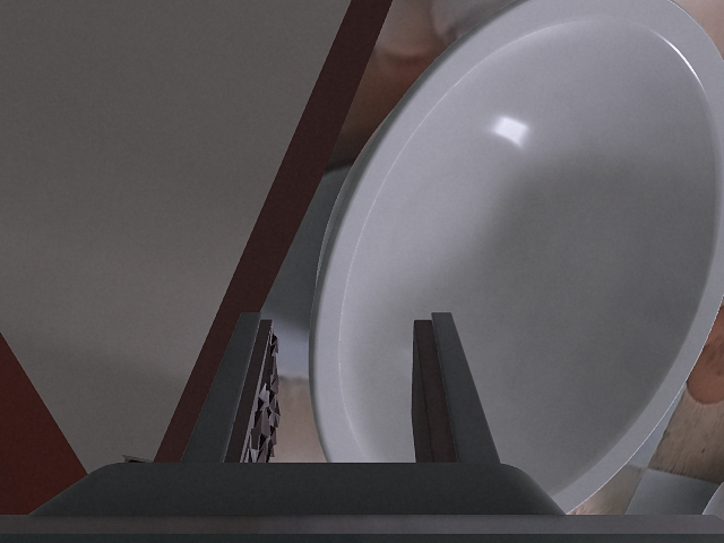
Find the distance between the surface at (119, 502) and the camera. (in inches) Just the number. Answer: 1.3
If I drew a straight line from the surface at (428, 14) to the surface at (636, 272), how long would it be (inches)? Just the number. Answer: 3.8
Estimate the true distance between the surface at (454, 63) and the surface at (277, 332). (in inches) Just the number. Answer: 3.3
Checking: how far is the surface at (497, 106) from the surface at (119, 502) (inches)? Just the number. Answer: 7.4
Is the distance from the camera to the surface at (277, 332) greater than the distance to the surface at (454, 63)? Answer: Yes.
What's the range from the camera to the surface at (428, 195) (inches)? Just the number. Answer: 8.4
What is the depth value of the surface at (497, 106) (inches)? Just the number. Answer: 8.2
